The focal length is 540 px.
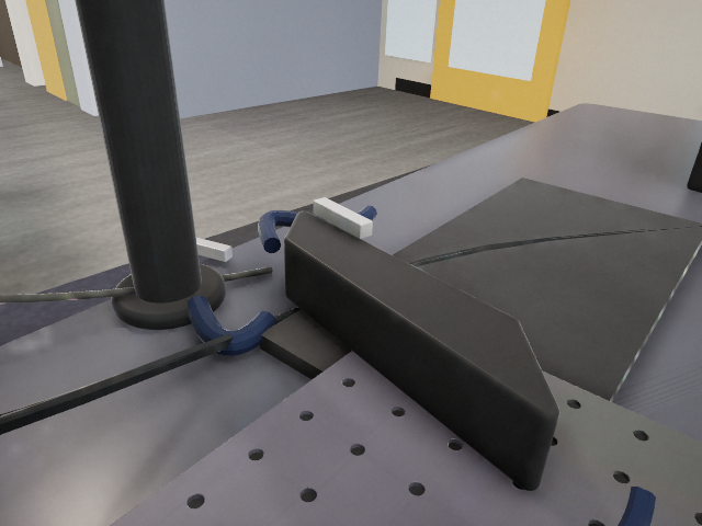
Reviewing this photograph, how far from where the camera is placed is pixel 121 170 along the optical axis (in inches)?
9.63

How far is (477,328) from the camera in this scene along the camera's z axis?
0.20m

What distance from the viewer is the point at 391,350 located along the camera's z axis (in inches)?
8.57

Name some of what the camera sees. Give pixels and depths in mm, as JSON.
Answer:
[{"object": "black wedge-shaped block", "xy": [489, 407], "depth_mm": 181}]

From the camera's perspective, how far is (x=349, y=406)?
21.2 centimetres

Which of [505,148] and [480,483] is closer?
[480,483]

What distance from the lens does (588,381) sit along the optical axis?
235mm

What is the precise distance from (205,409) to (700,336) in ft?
0.83

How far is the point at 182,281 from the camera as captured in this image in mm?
277

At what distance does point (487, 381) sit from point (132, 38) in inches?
7.53

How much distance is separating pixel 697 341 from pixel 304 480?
0.726 feet

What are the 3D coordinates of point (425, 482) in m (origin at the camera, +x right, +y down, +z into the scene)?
(0.025, 0.074, 0.181)

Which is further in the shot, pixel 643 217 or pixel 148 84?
pixel 643 217

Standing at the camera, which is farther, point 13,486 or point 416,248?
point 416,248

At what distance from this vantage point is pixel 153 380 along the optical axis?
0.788 feet

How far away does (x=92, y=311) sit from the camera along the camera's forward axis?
0.29m

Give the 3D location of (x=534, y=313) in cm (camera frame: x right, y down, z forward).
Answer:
(9.6, 2.7, 28.1)

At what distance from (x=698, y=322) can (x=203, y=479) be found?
0.27 meters
